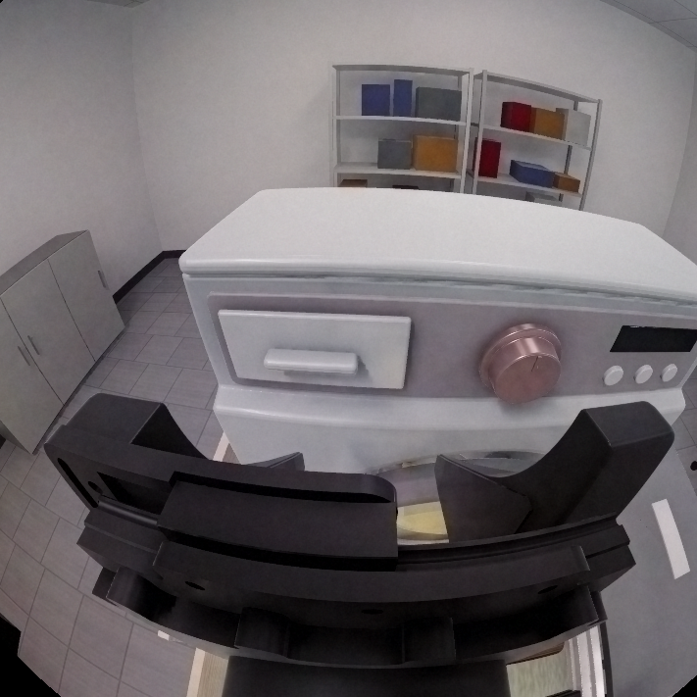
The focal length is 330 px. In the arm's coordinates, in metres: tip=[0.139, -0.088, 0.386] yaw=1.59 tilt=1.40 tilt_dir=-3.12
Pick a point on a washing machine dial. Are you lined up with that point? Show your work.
Washing machine dial: at (524, 372)
Spot straight below the gripper: (364, 585)
Offset right in the image ≈ 0.079 m
Offset up in the image ≈ 0.030 m
Image right, in the arm's axes = (cos(yaw), sin(yaw)) = (cos(1.59), sin(1.59)) = (-0.019, 1.000)
Image up, in the arm's axes = (-sin(yaw), cos(yaw)) = (-1.000, -0.019)
Move = offset right · image right + offset up · image up = 0.079 · (-0.019, 1.000) + 0.030 · (-1.000, -0.019) = (-0.032, 0.078) m
New position = tip + move = (0.139, -0.088) + (-0.032, 0.078) = (0.107, -0.010) m
Distance to move = √((-0.032)² + 0.078²) = 0.084 m
Lined up (within 0.02 m)? 0.084 ≥ 0.02, so no
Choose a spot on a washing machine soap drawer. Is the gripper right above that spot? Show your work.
Washing machine soap drawer: at (356, 341)
Spot straight below the gripper: (364, 585)
Offset right in the image ≈ -0.008 m
Offset up in the image ≈ 0.048 m
Image right, in the arm's axes = (cos(yaw), sin(yaw)) = (cos(1.59), sin(1.59)) = (-0.019, 1.000)
Image up, in the arm's axes = (-sin(yaw), cos(yaw)) = (-1.000, -0.019)
Move = offset right · image right + offset up · image up = -0.008 · (-0.019, 1.000) + 0.048 · (-1.000, -0.019) = (-0.048, -0.009) m
New position = tip + move = (0.139, -0.088) + (-0.048, -0.009) = (0.091, -0.097) m
Distance to move = √((-0.048)² + (-0.009)²) = 0.049 m
Lined up (within 0.02 m)? 0.049 ≥ 0.02, so no
